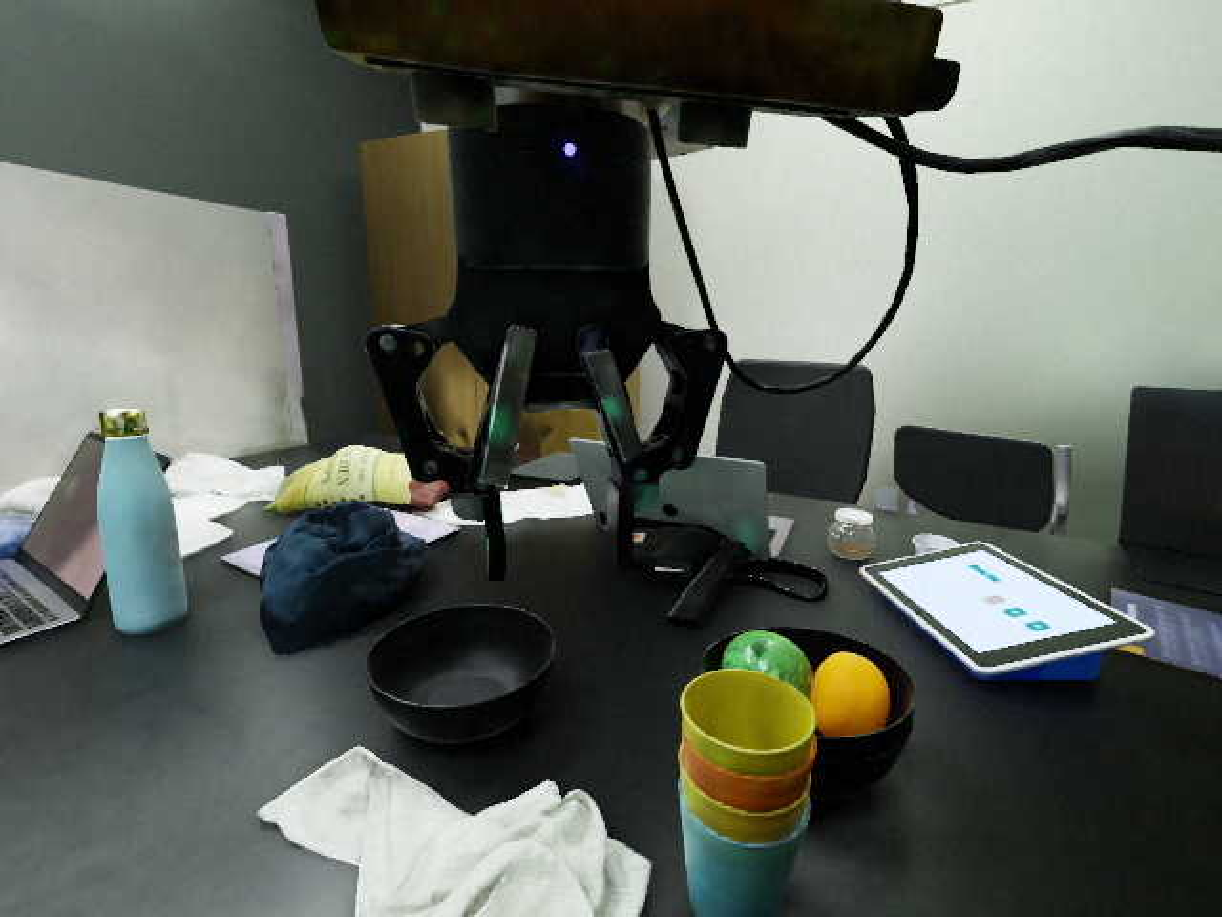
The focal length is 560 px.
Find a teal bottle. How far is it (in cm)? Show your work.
Location: (140, 579)
Edges: (121, 409), (153, 632)
Size in pixels = √((153 − 121)² + (632 − 409)²) = 225 px
Real size ≈ 25.6 cm
Distance from the camera = focal length × real size / size in pixels = 560 × 25.6 / 225 = 63.7 cm
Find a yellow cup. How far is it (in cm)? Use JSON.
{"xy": [715, 715], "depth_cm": 36.8}
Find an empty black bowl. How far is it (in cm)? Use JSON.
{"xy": [480, 656], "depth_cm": 59.8}
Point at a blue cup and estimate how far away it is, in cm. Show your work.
Location: (726, 879)
Edges: (683, 844), (794, 862)
Size in pixels = √((794 − 683)² + (862 − 844)²) = 112 px
Real size ≈ 6.5 cm
Distance from the camera = focal length × real size / size in pixels = 560 × 6.5 / 112 = 32.5 cm
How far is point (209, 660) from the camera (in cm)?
60.1
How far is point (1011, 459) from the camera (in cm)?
131.7
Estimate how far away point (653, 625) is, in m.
0.695
